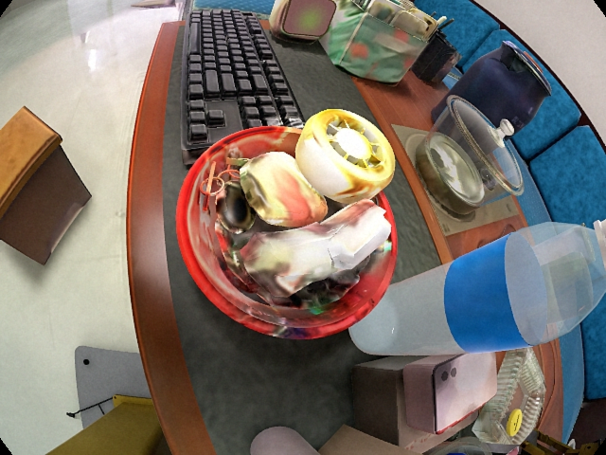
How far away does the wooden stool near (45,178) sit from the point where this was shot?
41.0 cm
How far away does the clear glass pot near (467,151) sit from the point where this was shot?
25.7 cm
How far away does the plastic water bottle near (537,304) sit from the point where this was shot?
7.0 cm
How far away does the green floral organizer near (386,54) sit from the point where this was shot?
36.6 cm
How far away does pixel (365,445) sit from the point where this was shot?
13.6 cm
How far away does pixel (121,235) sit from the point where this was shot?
65.3 cm
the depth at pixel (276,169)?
18.3 cm
